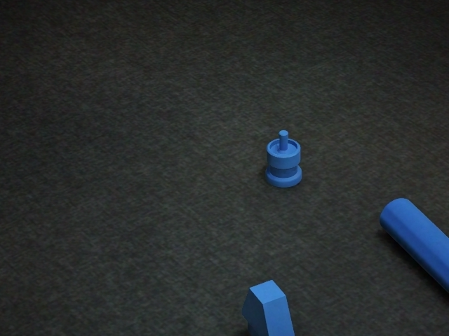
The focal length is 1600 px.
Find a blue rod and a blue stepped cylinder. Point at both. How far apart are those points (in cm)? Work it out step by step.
Blue rod: pixel (407, 219), depth ≈ 60.0 cm
Blue stepped cylinder: pixel (290, 176), depth ≈ 64.1 cm
Gap across the image ≈ 4.5 cm
Depth gap = 64.1 − 60.0 = 4.1 cm
Straight-line distance = √(gap across the image² + depth gap²) = √(4.5² + 4.1²) = 6.1 cm
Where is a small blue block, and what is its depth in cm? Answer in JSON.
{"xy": [263, 313], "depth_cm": 54.8}
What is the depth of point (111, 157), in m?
0.66
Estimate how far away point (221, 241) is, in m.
0.62
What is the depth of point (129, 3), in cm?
76.4
